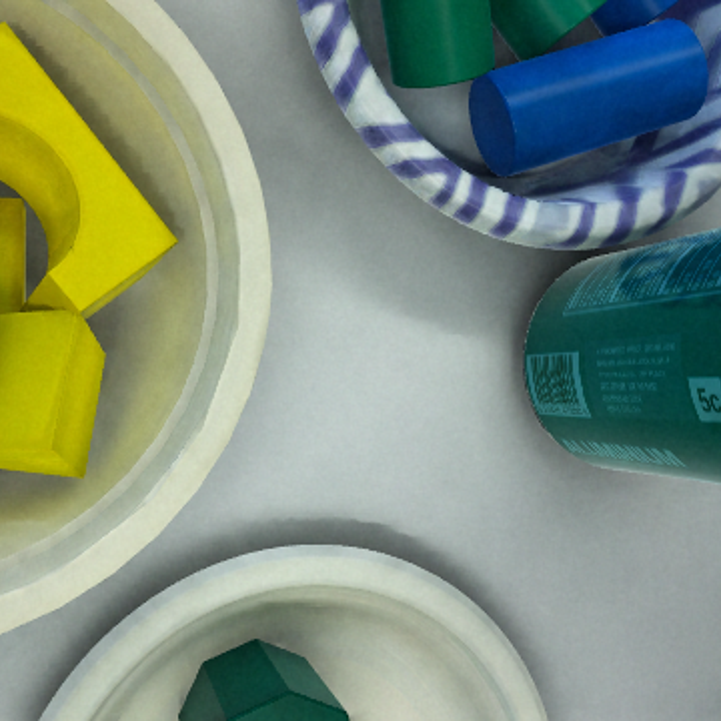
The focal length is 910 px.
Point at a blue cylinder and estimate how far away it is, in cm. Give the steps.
Location: (649, 93)
Opposite edges: (472, 132), (704, 59)
Size in the image = √((704 - 472)² + (132 - 59)²) = 243 px
Actual size ≈ 6.5 cm
Depth = focal length × actual size / size in the image = 910 × 6.5 / 243 = 24.3 cm
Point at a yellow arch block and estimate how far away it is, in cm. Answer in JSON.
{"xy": [69, 171], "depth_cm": 19.8}
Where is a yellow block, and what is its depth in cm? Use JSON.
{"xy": [3, 405], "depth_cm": 19.3}
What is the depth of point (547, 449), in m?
0.280
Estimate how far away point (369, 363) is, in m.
0.265
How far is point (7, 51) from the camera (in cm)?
19.7
